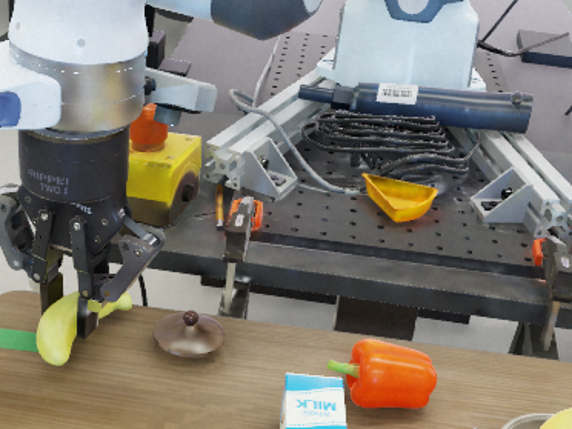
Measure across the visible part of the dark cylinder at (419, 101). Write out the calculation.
True size ≈ 23.5 cm
Endpoints: (298, 89), (530, 113)
Size in pixels = √((530 − 298)² + (113 − 89)²) = 233 px
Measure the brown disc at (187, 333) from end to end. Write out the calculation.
True size ≈ 5.6 cm
Endpoints: (152, 333), (225, 333)
Size in pixels = 225 − 152 = 73 px
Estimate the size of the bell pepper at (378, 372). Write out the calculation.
True size ≈ 6.6 cm
Endpoints: (341, 372), (436, 372)
Size in pixels = 436 − 341 = 95 px
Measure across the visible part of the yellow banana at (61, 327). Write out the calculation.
True size ≈ 2.8 cm
Endpoints: (38, 326), (76, 329)
Size in pixels = √((76 − 38)² + (329 − 326)²) = 38 px
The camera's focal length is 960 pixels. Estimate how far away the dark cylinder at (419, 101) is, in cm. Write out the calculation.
Depth = focal length × true size ÷ size in pixels = 960 × 23.5 ÷ 233 = 96.8 cm
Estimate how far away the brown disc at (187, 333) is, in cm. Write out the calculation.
Depth = focal length × true size ÷ size in pixels = 960 × 5.6 ÷ 73 = 73.6 cm
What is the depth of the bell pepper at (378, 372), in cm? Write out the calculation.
Depth = focal length × true size ÷ size in pixels = 960 × 6.6 ÷ 95 = 66.7 cm
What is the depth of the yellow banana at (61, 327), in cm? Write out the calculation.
Depth = focal length × true size ÷ size in pixels = 960 × 2.8 ÷ 38 = 70.7 cm
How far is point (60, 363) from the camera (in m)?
0.687
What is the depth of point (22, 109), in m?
0.590
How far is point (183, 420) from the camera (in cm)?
66.3
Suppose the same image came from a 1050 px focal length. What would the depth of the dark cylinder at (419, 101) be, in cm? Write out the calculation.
Depth = focal length × true size ÷ size in pixels = 1050 × 23.5 ÷ 233 = 105.9 cm
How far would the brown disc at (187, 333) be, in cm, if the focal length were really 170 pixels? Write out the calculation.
Depth = focal length × true size ÷ size in pixels = 170 × 5.6 ÷ 73 = 13.0 cm
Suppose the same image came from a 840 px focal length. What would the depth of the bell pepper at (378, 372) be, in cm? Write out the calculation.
Depth = focal length × true size ÷ size in pixels = 840 × 6.6 ÷ 95 = 58.4 cm
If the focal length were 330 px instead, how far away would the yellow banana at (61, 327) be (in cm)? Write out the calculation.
Depth = focal length × true size ÷ size in pixels = 330 × 2.8 ÷ 38 = 24.3 cm
